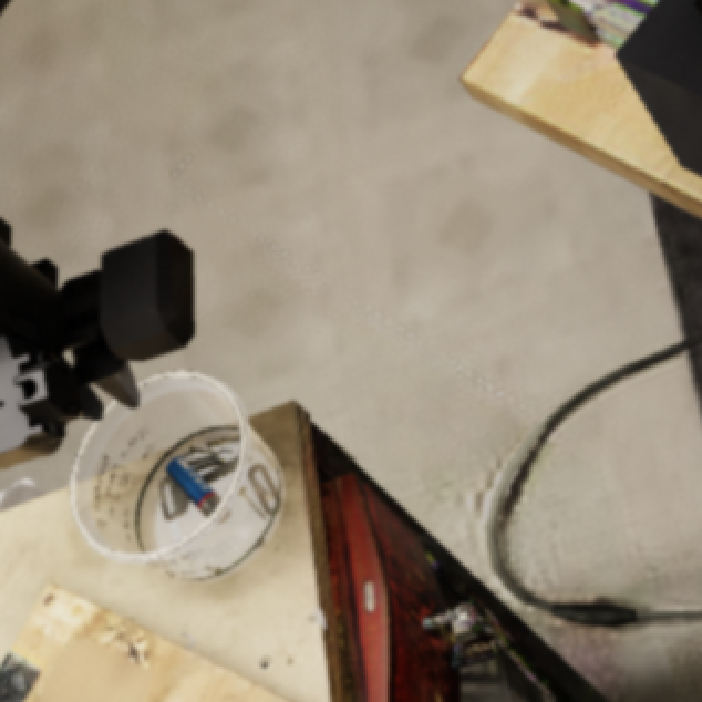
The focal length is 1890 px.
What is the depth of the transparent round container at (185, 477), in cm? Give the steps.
Physical span ≈ 11.2 cm
Edges: (86, 540), (255, 434)
Span in pixels = √((255 − 86)² + (540 − 434)²) = 199 px
Depth = focal length × physical span ÷ span in pixels = 1890 × 11.2 ÷ 199 = 106.4 cm
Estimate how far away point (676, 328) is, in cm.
207.0
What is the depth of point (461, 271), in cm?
225.0
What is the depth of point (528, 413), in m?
2.123
